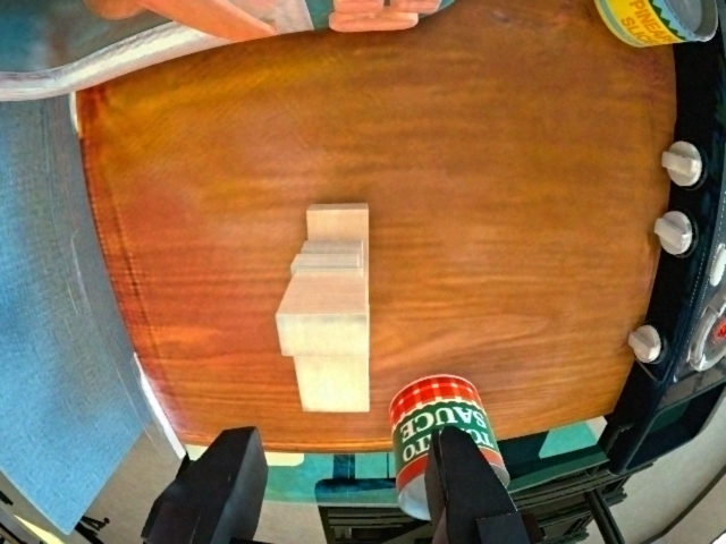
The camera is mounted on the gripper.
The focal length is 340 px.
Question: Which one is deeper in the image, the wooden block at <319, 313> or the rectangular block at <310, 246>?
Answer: the rectangular block

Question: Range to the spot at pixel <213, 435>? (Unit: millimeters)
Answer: 255 millimetres

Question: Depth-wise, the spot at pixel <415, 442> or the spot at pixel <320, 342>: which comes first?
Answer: the spot at pixel <320, 342>

